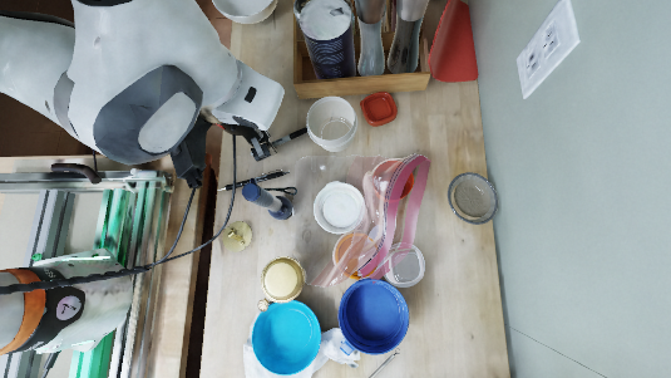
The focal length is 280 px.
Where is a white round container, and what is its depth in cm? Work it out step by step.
Pixel: (348, 202)
Endpoints: (329, 232), (345, 183)
Apparent span = sqrt((345 - 329)^2 + (232 - 183)^2) = 52 px
Actual span: about 9.6 cm
Distance = focal length * actual span / apparent span = 280 * 9.6 / 52 = 51.7 cm
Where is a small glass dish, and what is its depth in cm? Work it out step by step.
Pixel: (479, 205)
Endpoints: (452, 178), (492, 218)
Apparent span = sqrt((492 - 452)^2 + (218 - 178)^2) = 57 px
Actual span: about 9.8 cm
Distance = focal length * actual span / apparent span = 280 * 9.8 / 57 = 48.1 cm
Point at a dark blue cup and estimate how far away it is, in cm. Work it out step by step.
Pixel: (369, 315)
Endpoints: (338, 318), (408, 315)
Apparent span = sqrt((408 - 338)^2 + (318 - 315)^2) = 70 px
Actual span: about 10.9 cm
Distance = focal length * actual span / apparent span = 280 * 10.9 / 70 = 43.6 cm
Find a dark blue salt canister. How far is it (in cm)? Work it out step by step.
Pixel: (335, 53)
Endpoints: (309, 58), (353, 48)
Apparent span = sqrt((353 - 309)^2 + (58 - 48)^2) = 45 px
Actual span: about 8.0 cm
Distance = focal length * actual span / apparent span = 280 * 8.0 / 45 = 49.8 cm
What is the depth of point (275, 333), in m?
0.50
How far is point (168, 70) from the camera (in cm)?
26.3
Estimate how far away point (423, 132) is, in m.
0.56
